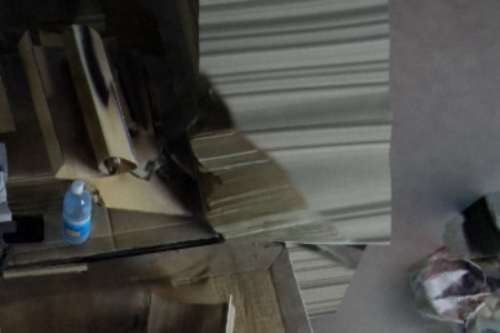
Any idea how wide the rolled brown sheet near (66,110) is? Use meters. Answer: 0.20
